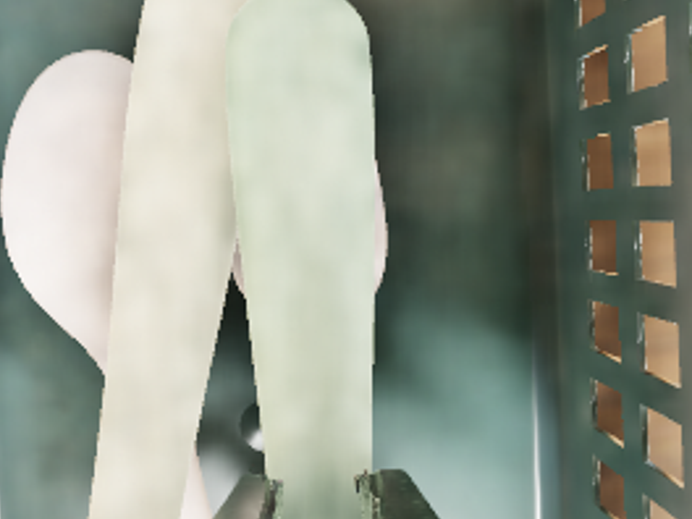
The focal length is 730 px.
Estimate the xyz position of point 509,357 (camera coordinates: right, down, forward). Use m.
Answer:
(0.029, 0.017, 0.130)

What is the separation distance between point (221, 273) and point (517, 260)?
0.053m

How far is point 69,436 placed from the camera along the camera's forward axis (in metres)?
0.129

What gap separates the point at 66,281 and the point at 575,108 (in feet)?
0.278

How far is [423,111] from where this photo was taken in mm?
126

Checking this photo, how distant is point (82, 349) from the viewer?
12.8cm

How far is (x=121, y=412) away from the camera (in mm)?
102

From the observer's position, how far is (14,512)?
0.426 feet

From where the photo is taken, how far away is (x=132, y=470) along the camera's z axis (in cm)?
10.0

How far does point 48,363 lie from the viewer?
0.420 feet

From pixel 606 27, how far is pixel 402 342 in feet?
0.200

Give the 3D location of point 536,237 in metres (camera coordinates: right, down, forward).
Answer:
(0.033, -0.004, 0.128)

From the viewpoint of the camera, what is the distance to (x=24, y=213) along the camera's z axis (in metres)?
0.116

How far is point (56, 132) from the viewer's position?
117 mm

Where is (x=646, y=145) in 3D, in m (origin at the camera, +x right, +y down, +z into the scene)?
(0.054, -0.021, 0.133)
